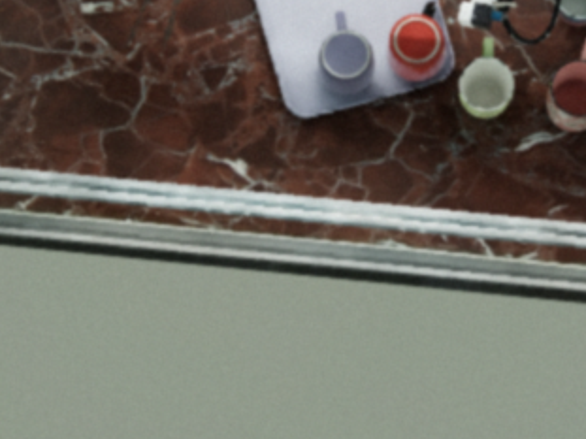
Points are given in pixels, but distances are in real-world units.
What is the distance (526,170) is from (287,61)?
400mm

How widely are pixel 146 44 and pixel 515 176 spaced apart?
599 mm

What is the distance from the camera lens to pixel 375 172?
14.374 ft

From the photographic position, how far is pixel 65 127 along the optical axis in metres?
4.405

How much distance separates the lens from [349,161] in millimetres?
4385

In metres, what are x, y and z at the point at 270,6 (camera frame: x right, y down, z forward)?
(-0.035, -0.327, 4.425)

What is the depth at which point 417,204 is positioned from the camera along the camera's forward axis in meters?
4.371

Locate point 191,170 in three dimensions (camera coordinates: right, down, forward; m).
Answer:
(-0.155, -0.074, 4.388)

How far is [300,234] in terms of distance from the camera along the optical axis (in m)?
4.367

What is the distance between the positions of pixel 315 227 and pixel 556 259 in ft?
1.201

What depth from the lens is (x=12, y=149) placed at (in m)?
4.401

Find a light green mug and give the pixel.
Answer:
(494, 85)

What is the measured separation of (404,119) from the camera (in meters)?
4.394

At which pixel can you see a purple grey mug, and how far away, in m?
[351,72], 4.318 m

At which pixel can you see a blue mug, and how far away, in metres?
(573, 6), 4.408 metres

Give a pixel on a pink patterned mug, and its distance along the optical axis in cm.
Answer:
[568, 110], 438.1 cm

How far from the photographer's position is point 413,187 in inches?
172.29

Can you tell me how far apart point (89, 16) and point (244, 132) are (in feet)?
0.989
